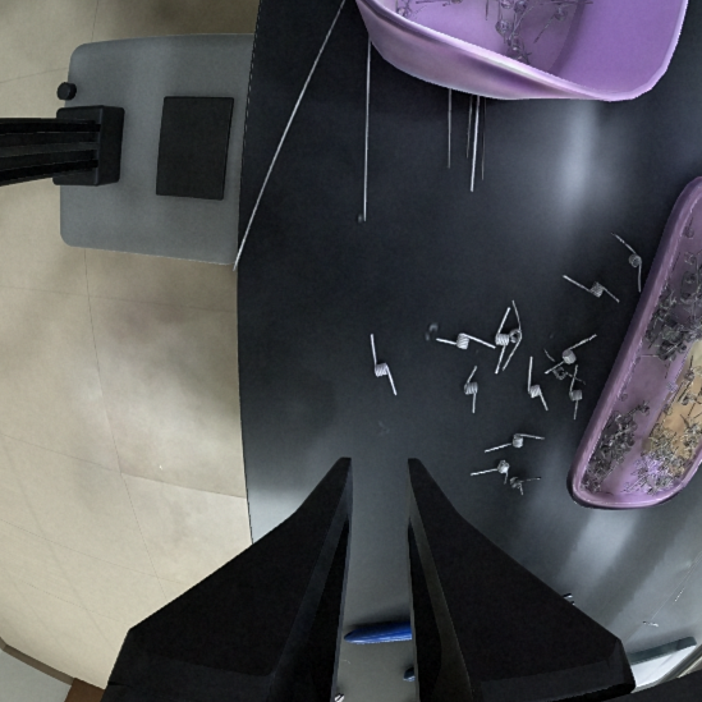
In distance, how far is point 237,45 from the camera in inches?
25.89

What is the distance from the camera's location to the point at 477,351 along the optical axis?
0.144m

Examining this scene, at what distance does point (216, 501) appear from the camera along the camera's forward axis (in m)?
1.381

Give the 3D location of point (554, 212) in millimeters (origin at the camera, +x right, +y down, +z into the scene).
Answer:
(63, -43, 122)

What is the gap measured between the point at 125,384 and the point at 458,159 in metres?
1.314

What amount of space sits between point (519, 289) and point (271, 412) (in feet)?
0.320

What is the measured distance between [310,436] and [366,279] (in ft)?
0.211

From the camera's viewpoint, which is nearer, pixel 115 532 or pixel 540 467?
pixel 540 467

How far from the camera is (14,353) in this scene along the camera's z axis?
3.973 feet

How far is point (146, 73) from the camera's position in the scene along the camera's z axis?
682 mm

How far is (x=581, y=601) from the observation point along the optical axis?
20.8 centimetres

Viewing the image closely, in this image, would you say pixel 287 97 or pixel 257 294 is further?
pixel 257 294

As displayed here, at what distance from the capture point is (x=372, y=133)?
11.7 cm

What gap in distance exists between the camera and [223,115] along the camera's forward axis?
0.711 m

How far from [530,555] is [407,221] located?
0.168 metres

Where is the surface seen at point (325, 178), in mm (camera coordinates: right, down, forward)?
(-8, -51, 124)

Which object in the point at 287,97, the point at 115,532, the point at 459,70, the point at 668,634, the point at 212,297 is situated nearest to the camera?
the point at 459,70
